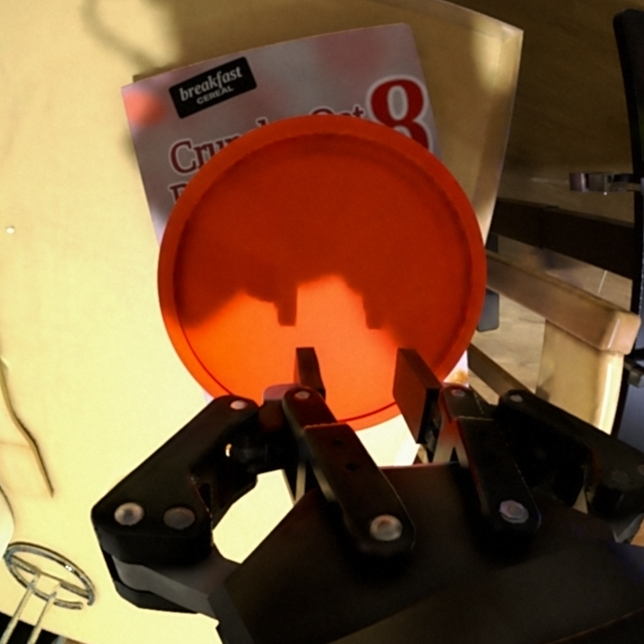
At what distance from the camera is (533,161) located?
106.2cm

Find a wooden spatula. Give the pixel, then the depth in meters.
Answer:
(8,433), 0.347 meters

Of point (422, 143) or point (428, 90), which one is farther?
point (428, 90)

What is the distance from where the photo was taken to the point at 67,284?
31.1cm

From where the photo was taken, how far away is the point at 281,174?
18.1 cm

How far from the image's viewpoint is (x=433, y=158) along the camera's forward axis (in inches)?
7.15

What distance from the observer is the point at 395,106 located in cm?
24.3

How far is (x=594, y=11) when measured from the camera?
0.91 metres

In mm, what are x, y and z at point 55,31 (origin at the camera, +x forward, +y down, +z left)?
(240, -225, 205)

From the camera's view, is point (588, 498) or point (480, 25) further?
point (480, 25)

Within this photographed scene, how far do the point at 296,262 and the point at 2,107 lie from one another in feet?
0.96

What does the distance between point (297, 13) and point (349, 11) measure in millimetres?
39

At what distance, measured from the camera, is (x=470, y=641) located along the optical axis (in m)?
0.03

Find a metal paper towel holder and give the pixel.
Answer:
(83, 579)

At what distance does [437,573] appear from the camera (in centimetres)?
6.7

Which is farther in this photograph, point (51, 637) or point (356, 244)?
point (51, 637)

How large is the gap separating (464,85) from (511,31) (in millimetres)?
70

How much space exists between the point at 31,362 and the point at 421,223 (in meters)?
0.35

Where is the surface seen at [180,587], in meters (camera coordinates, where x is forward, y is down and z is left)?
(0.068, 0.050, 0.025)
